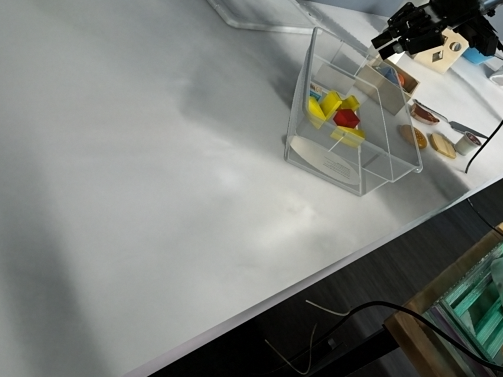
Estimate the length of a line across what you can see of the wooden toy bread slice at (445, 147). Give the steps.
Actual size ≈ 6.6 cm
Edges: (430, 139), (455, 153)
Size in pixels = sqrt((455 - 430)^2 + (153 - 139)^2) = 29 px
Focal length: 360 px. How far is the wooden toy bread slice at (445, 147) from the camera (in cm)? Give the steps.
Depth = focal length * actual size / size in pixels = 360 * 6.6 / 29 = 81.9 cm
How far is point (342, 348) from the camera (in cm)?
150.9
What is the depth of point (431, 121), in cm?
92.7
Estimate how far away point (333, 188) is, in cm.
58.7
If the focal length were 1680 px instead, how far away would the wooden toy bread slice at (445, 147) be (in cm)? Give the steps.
Depth = focal length * actual size / size in pixels = 1680 * 6.6 / 29 = 382.3 cm
